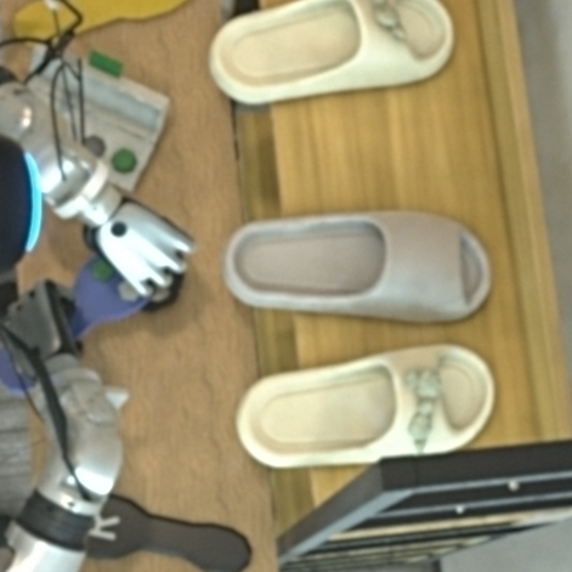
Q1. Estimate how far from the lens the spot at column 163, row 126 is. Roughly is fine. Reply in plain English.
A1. The camera is 5 ft from the spot at column 163, row 126.

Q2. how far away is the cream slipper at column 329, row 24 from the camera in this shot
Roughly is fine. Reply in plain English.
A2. Its depth is about 5 ft.

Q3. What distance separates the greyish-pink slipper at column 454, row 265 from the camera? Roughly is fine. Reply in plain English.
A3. Looks like 4 ft.

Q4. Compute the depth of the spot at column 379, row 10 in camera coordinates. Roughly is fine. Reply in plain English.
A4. Looks like 5 ft.

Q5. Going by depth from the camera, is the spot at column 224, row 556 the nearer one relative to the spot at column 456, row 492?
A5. No

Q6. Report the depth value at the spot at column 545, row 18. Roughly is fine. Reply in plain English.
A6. Maybe 5 ft.

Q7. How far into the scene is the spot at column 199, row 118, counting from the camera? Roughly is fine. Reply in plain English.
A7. About 5 ft from the camera.

